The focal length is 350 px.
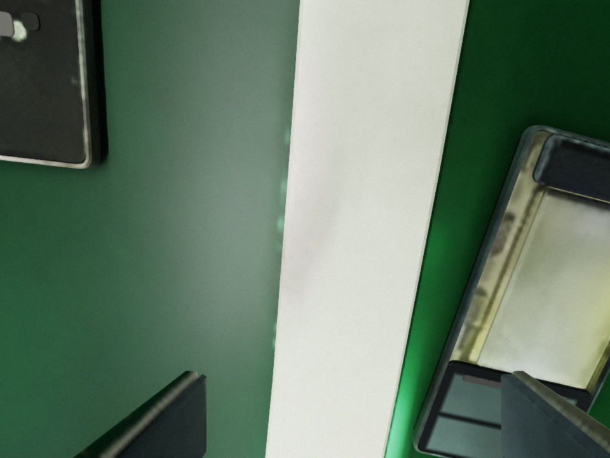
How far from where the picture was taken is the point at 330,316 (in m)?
0.150

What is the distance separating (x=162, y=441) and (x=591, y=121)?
181 millimetres

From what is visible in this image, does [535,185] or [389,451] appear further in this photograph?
[389,451]

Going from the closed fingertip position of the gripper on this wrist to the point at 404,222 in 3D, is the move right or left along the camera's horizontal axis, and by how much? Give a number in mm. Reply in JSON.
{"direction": "right", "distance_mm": 26}

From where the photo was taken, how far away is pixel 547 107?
0.134 m

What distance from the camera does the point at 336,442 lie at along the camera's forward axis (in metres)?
0.166

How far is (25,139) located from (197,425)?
0.125 meters

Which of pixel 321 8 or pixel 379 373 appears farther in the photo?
pixel 379 373

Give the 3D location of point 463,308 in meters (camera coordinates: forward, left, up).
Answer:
(0.152, -0.072, -0.036)

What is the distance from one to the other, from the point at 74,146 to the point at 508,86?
0.559ft

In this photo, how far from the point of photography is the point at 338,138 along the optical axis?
13.1 cm

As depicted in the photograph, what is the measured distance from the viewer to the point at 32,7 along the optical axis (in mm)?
133

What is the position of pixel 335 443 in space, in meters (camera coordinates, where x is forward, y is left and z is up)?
(0.167, -0.015, -0.101)

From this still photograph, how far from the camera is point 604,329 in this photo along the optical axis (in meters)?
0.146

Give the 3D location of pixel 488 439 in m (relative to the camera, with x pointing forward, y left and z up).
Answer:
(0.167, -0.092, -0.105)

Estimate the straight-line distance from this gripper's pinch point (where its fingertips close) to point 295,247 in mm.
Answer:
66

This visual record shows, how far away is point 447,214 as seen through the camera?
0.492 feet

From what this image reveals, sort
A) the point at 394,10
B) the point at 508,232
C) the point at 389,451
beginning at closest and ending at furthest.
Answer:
the point at 394,10 < the point at 508,232 < the point at 389,451

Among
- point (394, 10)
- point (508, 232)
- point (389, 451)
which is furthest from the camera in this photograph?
point (389, 451)

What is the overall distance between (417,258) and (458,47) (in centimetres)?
7.9

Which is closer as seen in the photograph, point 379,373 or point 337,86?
point 337,86

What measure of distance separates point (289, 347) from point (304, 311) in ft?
0.061

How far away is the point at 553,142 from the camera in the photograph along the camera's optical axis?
0.425ft

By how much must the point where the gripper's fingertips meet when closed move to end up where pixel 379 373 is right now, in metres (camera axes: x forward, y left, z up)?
(0.059, -0.020, -0.014)

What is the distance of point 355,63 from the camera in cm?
12.4

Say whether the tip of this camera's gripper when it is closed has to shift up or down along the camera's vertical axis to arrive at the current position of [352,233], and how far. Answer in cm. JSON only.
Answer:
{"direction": "up", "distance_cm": 4.8}

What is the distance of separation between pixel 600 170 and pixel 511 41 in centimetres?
6.2
